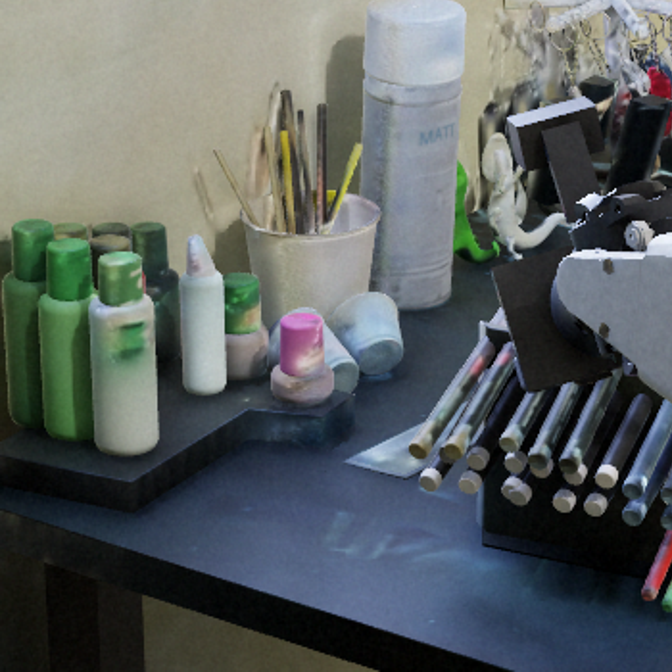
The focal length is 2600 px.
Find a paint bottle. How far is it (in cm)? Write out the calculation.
Location: (304, 365)
Edges: (302, 313), (302, 402)
Span in pixels = 402 − 313 = 89 px
Actual span ≈ 5.4 cm
Depth = focal length × actual span ÷ span in pixels = 2600 × 5.4 ÷ 89 = 157.8 cm
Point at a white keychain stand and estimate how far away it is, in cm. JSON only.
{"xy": [651, 91], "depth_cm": 193.7}
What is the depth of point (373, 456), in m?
1.545
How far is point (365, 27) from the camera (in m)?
1.722
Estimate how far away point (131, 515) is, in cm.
146.6
